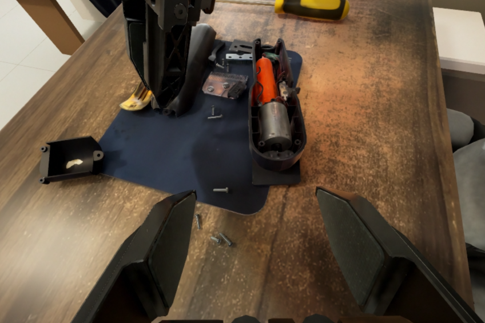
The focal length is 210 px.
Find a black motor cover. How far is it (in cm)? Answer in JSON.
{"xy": [71, 150], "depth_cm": 20.2}
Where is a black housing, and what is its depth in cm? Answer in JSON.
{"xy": [274, 154], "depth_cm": 16.7}
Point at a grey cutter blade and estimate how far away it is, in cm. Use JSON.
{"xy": [246, 44], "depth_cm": 26.8}
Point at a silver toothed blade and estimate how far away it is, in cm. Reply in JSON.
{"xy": [219, 79], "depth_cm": 24.2}
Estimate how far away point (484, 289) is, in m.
0.206
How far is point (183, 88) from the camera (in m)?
0.217
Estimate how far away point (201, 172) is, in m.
0.195
